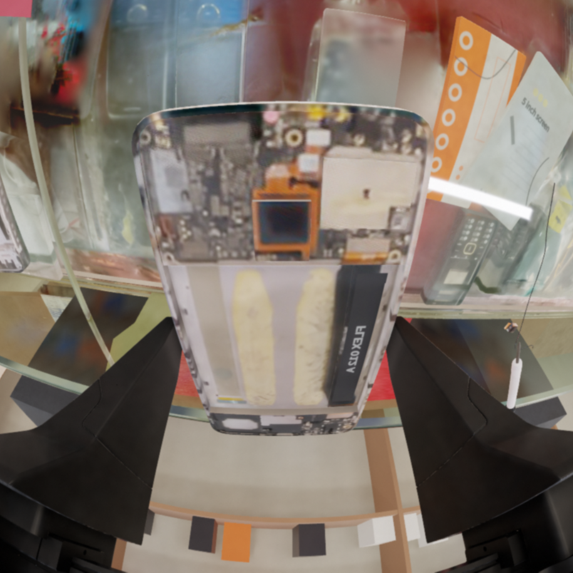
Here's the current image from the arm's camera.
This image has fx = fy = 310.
Question: How far would my fingertips travel in a straight line to get to the slender white rod near (513, 394)?
Answer: The slender white rod near (513, 394) is 22.1 centimetres away.

